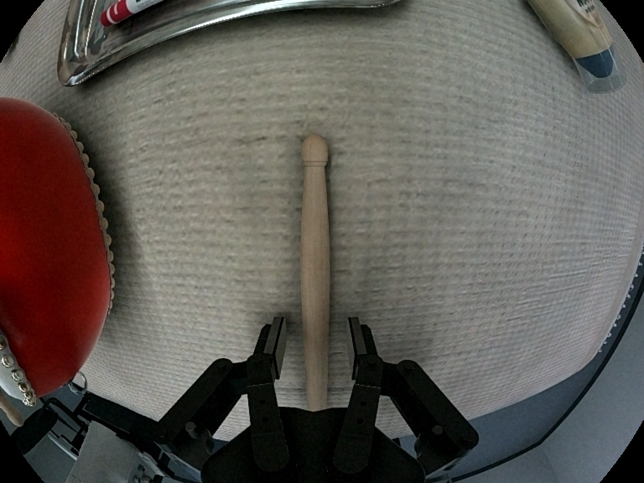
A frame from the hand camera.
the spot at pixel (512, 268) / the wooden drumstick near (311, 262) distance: 155 mm
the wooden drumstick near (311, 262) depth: 134 mm
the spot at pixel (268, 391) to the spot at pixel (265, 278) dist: 76 mm
